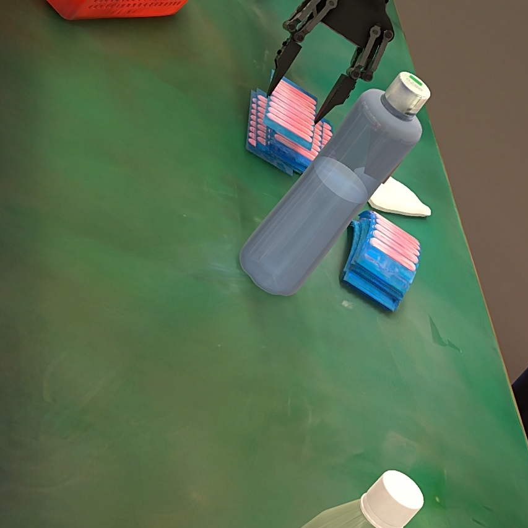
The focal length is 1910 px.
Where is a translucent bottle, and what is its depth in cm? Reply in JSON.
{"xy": [324, 208], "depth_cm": 163.6}
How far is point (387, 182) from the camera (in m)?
1.976
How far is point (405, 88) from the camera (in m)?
1.586
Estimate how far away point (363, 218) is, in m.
1.855
